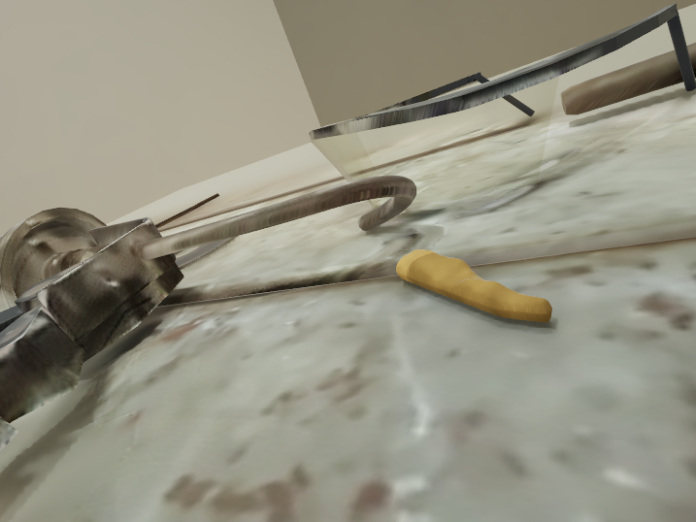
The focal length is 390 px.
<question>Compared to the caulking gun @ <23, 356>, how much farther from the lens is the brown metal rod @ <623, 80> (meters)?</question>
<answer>My estimate is 0.092 meters.</answer>
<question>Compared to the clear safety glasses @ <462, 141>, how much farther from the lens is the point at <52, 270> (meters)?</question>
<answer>My estimate is 0.031 meters.</answer>
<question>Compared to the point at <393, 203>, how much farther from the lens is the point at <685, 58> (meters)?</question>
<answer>My estimate is 0.028 meters.</answer>
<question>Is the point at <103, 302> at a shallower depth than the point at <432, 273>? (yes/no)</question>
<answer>No</answer>
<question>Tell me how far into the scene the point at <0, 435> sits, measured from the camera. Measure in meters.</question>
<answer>Looks like 0.098 meters.</answer>
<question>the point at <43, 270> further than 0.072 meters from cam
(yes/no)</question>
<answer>Yes</answer>
